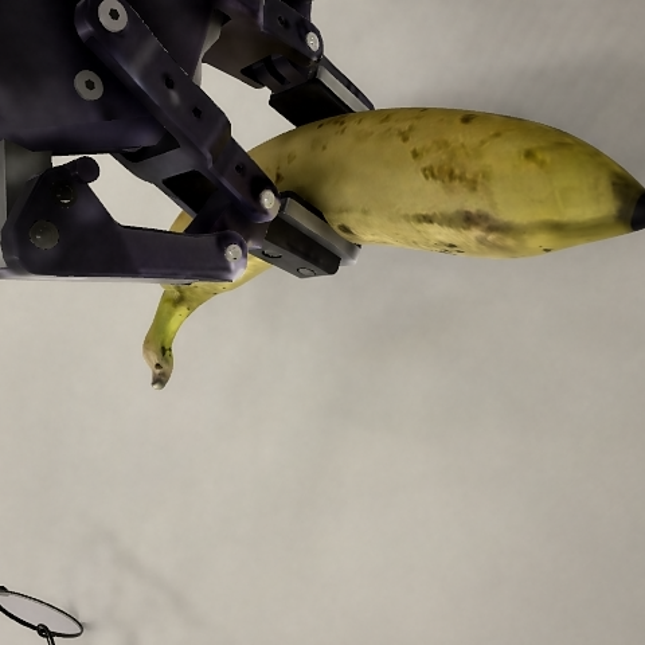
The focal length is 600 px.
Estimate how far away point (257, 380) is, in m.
0.268
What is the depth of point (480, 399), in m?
0.191
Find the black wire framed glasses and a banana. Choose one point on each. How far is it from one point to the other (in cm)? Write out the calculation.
Black wire framed glasses: at (57, 620), depth: about 28.7 cm
Banana: at (415, 196), depth: about 15.0 cm
Gap in the image plane: about 22.5 cm
Depth gap = 28.7 - 15.0 = 13.7 cm
Distance = sqrt(gap in the image plane^2 + depth gap^2) = sqrt(22.5^2 + 13.7^2) = 26.3 cm
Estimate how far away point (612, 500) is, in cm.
15.6
